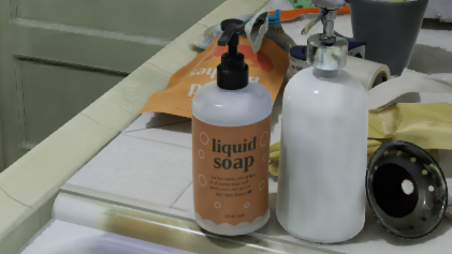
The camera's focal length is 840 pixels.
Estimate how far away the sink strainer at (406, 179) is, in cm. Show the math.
Actual span ≈ 8.3 cm
Endpoints: (406, 141), (406, 238)
Span in pixels = 238 - 141 = 97 px
Depth = focal length × actual span / span in pixels = 840 × 8.3 / 97 = 71.9 cm
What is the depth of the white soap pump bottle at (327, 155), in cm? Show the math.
Actual span ≈ 7.2 cm
Endpoints: (279, 153), (367, 157)
Span in pixels = √((367 - 279)² + (157 - 153)²) = 88 px
Depth = focal length × actual span / span in pixels = 840 × 7.2 / 88 = 68.7 cm
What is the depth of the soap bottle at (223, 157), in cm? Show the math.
Actual span ≈ 6.3 cm
Endpoints: (192, 158), (269, 157)
Span in pixels = √((269 - 192)² + (158 - 157)²) = 77 px
Depth = focal length × actual span / span in pixels = 840 × 6.3 / 77 = 68.7 cm
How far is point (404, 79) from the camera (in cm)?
85.1
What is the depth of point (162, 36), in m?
2.117
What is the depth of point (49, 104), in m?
2.311
